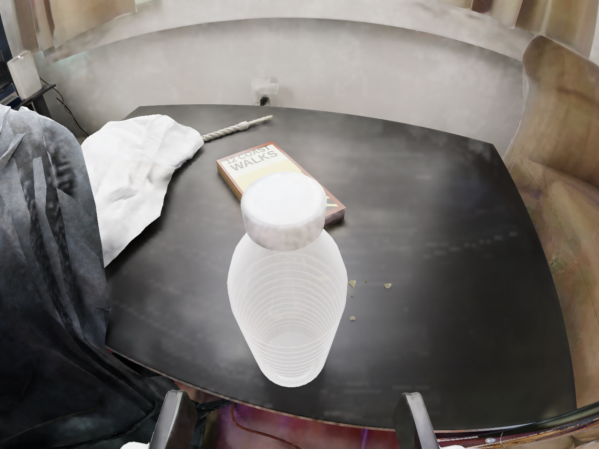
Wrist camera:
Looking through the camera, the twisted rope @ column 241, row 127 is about 516 millimeters away.
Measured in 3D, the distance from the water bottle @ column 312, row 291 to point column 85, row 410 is 485 millimeters.
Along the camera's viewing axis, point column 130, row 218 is 329 millimeters out.
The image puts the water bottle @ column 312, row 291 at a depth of 107 millimeters.
